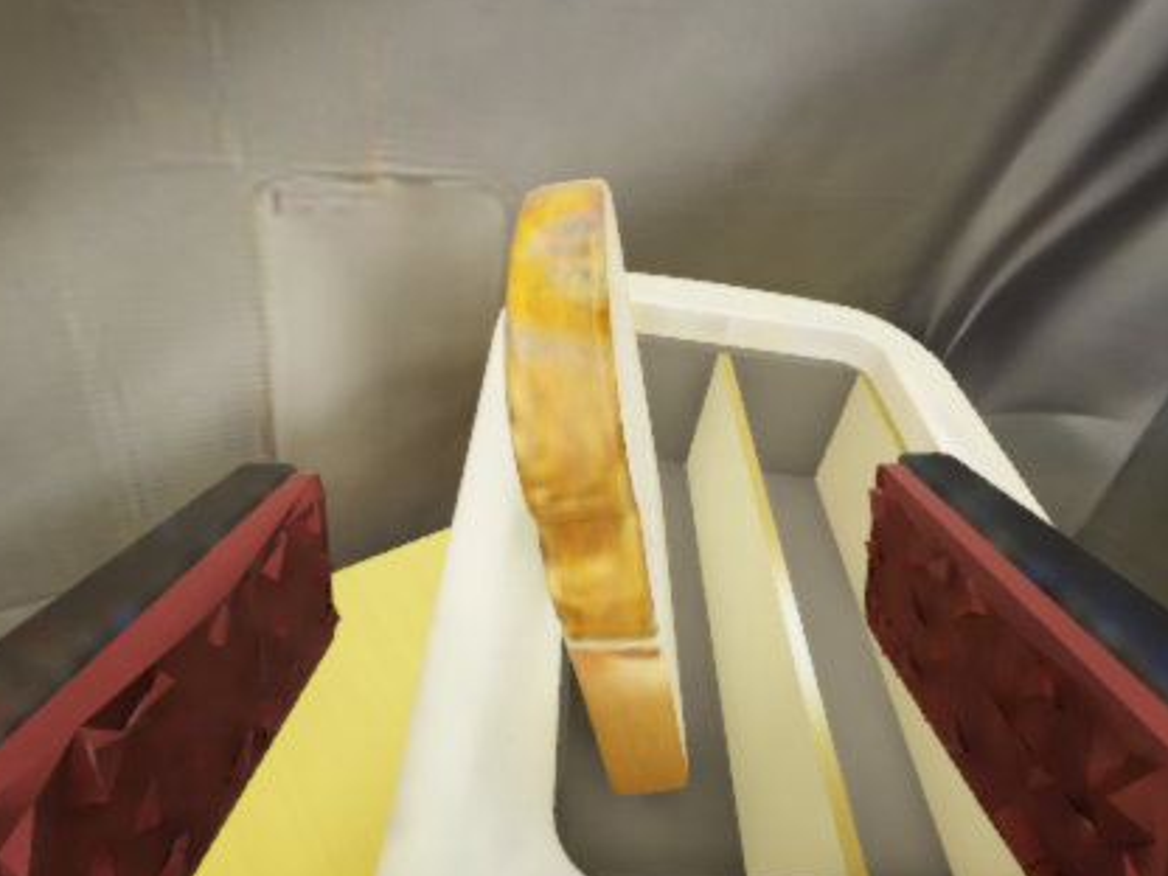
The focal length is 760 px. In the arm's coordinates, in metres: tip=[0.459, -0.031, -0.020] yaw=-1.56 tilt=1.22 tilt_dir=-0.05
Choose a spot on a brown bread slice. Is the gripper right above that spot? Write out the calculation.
Brown bread slice: at (610, 518)
Going straight down, the gripper lands at: (545, 794)
Offset right in the picture ≈ 0.005 m
Offset up in the picture ≈ 0.030 m
Picture right, in the arm's axes = (cos(yaw), sin(yaw)) = (cos(-1.56), sin(-1.56)) = (0.011, -1.000)
Picture up, in the arm's axes = (-sin(yaw), cos(yaw)) = (1.000, 0.011)
Move = offset right × picture right + offset up × picture up = 0.005 × (0.011, -1.000) + 0.030 × (1.000, 0.011) = (0.030, -0.005) m
Target = tip + move = (0.459, -0.031) + (0.030, -0.005) = (0.489, -0.036) m
Length of the move = √(0.030² + (-0.005)²) = 0.030 m
Lined up (within 0.02 m)? 0.030 ≥ 0.02, so no
